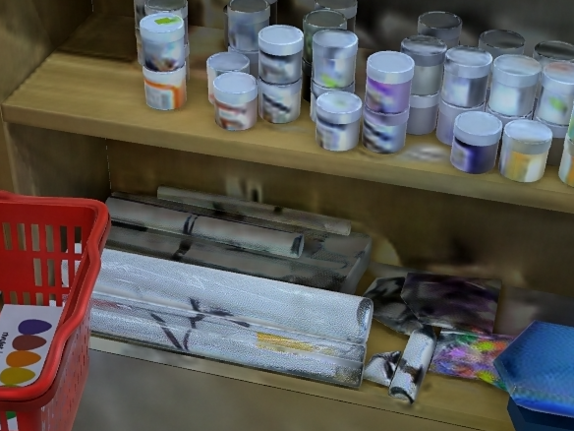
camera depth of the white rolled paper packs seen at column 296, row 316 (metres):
1.4
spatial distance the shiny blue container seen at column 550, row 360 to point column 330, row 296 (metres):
0.3
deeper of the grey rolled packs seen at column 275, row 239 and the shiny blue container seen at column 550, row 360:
grey rolled packs
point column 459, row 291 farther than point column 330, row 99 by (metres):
0.3
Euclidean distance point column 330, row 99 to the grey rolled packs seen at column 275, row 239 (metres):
0.4
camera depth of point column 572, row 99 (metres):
1.1
